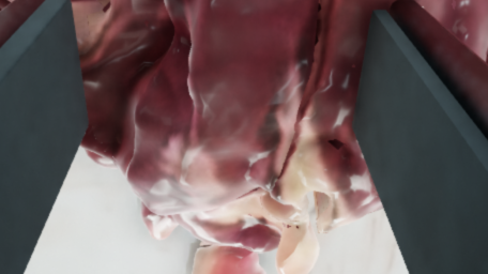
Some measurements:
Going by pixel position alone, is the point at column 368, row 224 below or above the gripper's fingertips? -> below
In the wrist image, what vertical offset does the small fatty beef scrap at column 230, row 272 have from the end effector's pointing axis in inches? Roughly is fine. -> down 5 inches
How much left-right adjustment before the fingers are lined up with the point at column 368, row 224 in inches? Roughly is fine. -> right 2 inches
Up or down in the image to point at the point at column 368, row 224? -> down
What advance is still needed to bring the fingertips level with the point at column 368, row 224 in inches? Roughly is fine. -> 3 inches
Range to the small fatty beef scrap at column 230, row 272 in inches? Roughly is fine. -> 7 inches
